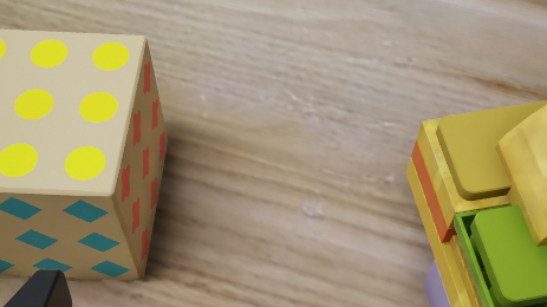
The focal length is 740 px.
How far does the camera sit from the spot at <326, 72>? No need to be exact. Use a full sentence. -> In camera coordinates, the spot at <326, 72> has a depth of 29 cm.
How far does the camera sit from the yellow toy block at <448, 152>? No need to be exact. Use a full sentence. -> In camera coordinates, the yellow toy block at <448, 152> has a depth of 21 cm.
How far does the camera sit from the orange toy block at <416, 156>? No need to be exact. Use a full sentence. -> In camera coordinates, the orange toy block at <416, 156> has a depth of 23 cm.
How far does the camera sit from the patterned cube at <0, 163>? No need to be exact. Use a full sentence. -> In camera coordinates, the patterned cube at <0, 163> has a depth of 20 cm.
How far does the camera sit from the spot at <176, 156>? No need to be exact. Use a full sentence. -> In camera coordinates, the spot at <176, 156> has a depth of 27 cm.
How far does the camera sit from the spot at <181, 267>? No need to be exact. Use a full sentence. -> In camera coordinates, the spot at <181, 267> has a depth of 25 cm.
